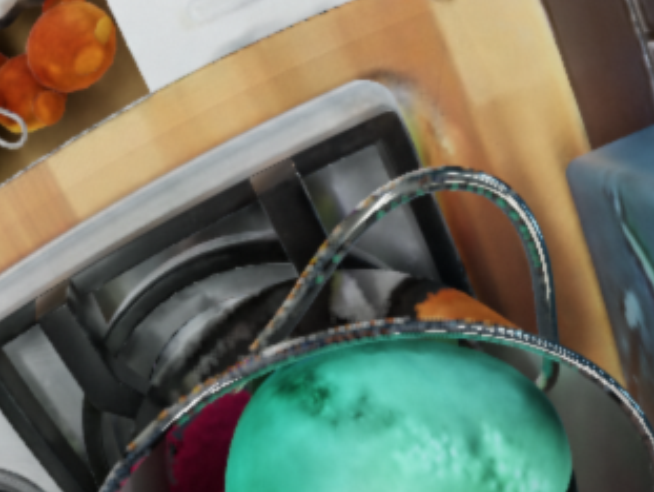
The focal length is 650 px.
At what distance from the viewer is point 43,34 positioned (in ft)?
0.710

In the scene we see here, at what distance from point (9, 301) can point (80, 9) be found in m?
0.112

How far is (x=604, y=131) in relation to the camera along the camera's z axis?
0.616ft

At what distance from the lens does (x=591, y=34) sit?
168 mm

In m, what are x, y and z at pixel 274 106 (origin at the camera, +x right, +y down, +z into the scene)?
(-0.016, -0.041, 0.187)

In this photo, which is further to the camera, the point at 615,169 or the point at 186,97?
the point at 186,97

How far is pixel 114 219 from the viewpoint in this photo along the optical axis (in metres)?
0.174

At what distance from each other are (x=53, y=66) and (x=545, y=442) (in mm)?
207

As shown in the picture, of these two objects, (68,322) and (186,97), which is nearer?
(68,322)

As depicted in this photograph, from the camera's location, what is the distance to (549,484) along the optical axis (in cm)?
10.0

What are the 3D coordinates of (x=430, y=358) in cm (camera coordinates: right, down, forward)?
(1.7, 1.9, 10.7)

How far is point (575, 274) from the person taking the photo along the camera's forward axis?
0.214 meters

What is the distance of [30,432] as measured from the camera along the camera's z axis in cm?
17.2

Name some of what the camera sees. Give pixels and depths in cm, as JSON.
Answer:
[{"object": "orange plush", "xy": [62, 53], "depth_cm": 21.8}]

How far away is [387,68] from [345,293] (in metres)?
0.087

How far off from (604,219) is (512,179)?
0.068 meters

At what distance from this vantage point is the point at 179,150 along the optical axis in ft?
0.612
